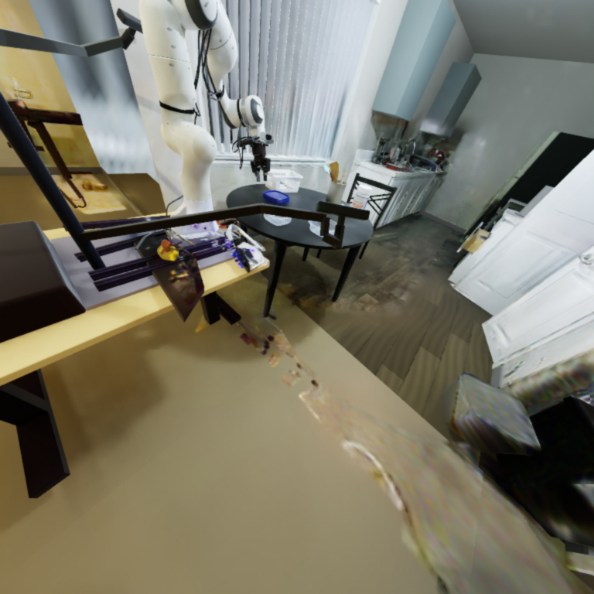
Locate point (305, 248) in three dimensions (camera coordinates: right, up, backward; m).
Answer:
(0.098, 0.535, -2.149)

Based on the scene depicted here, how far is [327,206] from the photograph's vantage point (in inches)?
23.37

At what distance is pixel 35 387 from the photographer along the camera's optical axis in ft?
2.983

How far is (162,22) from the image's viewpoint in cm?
50.9

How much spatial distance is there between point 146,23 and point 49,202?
536mm

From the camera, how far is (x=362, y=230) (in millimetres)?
1343

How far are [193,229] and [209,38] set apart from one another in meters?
0.612

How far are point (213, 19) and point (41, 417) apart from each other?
159.7cm

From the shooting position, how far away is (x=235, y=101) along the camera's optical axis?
2.917 ft

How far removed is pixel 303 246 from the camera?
3.481 ft

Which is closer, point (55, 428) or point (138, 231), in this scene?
point (138, 231)

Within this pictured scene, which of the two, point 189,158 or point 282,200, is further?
point 282,200

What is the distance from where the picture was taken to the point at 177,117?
26.40 inches

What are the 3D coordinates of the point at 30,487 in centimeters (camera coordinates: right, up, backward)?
(-95.7, -68.5, -69.8)

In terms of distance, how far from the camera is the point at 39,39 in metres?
0.531

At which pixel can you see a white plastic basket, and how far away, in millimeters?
(275, 179), 1489 millimeters

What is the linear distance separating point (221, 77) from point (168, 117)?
31.1 cm

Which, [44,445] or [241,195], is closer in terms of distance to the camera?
[44,445]
